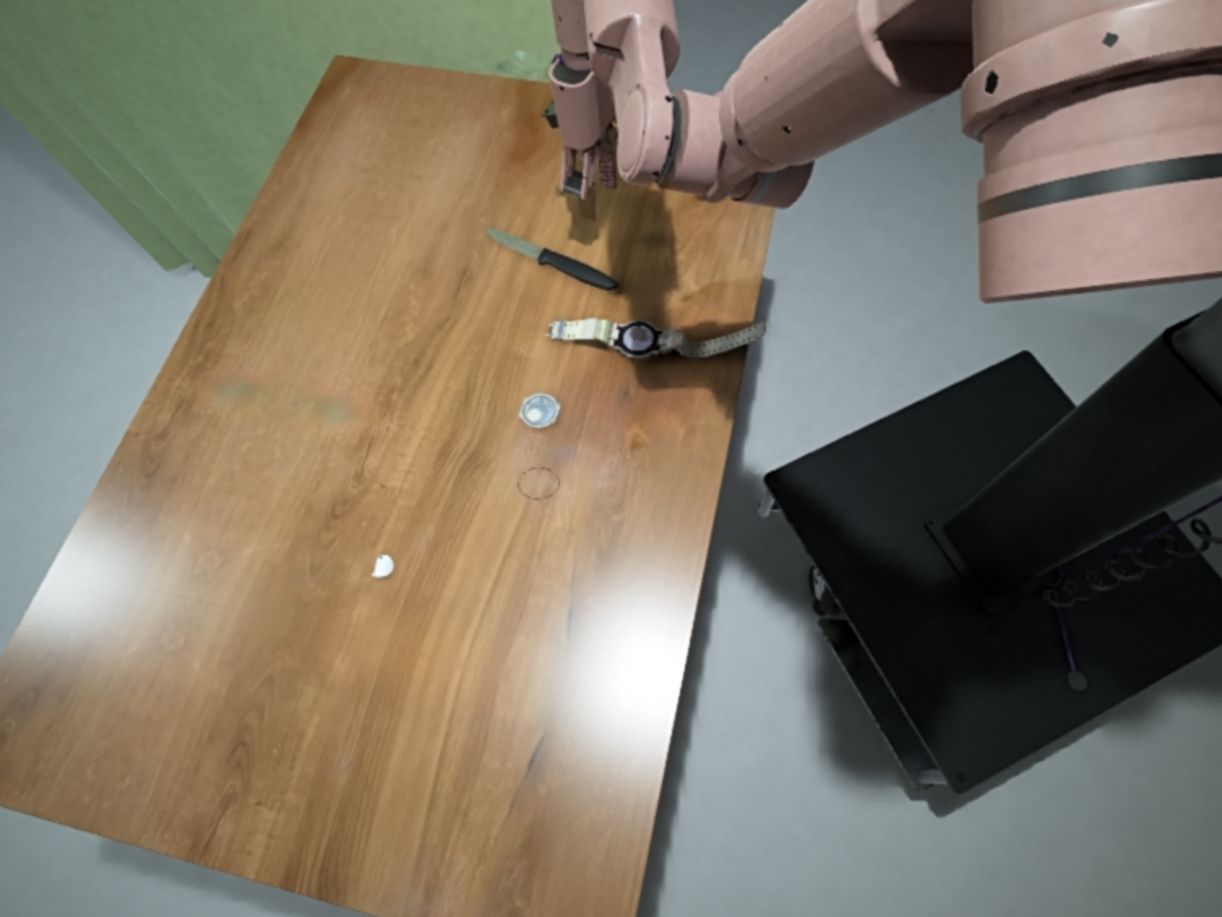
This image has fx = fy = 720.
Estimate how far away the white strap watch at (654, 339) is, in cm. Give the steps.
True span ~ 24.0 cm
Edge pixels: (550, 337), (751, 341)
Span in the image = sqrt((751 - 550)**2 + (341 - 337)**2) = 201 px
Distance = focal length * true span / span in the image = 720 * 24.0 / 201 = 86.0 cm
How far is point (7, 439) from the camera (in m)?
1.703
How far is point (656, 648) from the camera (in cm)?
72.7
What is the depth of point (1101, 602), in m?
1.144
